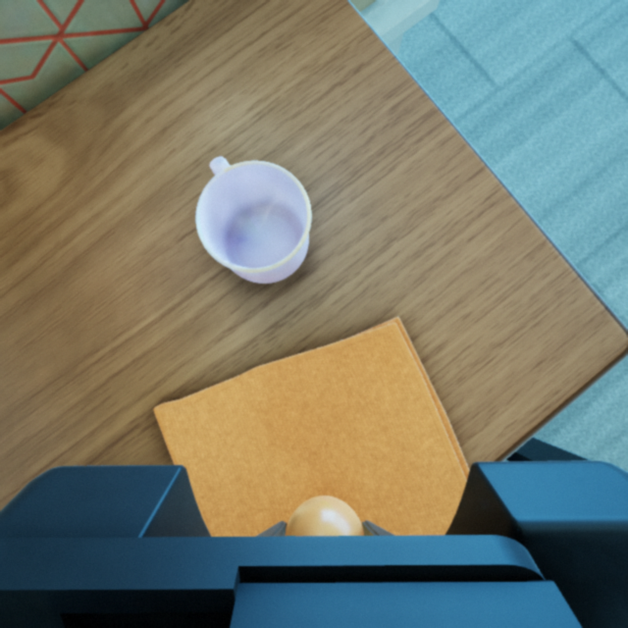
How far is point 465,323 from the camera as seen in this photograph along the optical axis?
20.0 cm

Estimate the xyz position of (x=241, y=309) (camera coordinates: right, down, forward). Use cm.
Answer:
(-4.1, -0.3, 20.1)

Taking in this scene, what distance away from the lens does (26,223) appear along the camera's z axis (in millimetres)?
207

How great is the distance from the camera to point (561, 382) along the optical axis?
197mm

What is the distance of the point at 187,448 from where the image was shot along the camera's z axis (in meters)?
0.187

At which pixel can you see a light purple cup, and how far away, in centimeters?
(232,214), 19.6 centimeters

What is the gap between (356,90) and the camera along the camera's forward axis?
215 mm

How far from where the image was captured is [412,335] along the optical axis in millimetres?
200

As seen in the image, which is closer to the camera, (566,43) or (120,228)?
(120,228)

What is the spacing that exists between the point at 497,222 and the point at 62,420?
0.889ft

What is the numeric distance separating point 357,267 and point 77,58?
0.209m

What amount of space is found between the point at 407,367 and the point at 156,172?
0.184 meters

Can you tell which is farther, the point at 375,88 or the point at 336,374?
the point at 375,88

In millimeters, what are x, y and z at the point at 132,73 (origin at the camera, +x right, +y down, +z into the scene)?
(-111, -148, 216)

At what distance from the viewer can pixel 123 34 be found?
8.53 inches

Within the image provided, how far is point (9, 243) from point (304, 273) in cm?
17.3

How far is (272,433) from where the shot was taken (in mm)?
187

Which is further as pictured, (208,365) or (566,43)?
(566,43)
